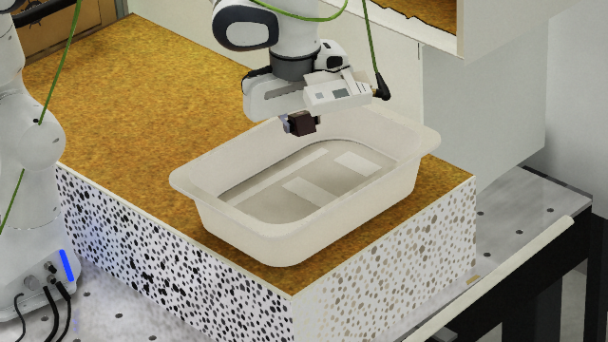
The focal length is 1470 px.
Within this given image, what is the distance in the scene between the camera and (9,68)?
8.164 ft

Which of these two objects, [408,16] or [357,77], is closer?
[357,77]

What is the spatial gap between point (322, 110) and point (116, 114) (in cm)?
62.2

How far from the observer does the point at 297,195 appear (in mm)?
2568

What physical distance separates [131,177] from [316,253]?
0.430 metres

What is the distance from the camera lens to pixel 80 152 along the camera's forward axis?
278.6 cm

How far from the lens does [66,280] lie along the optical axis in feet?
8.975

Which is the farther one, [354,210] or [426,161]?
[426,161]

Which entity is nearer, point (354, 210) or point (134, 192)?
point (354, 210)

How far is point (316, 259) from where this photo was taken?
245.4 centimetres

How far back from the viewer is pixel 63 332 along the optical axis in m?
2.654

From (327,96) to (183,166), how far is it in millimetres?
294

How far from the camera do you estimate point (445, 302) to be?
2657 millimetres

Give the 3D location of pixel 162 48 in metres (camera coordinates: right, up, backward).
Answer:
(-0.299, 0.258, -3.116)

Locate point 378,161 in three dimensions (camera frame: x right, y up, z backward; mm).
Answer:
(134, 18, -2646)

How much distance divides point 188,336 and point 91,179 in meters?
0.346

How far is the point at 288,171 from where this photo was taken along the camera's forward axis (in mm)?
2634
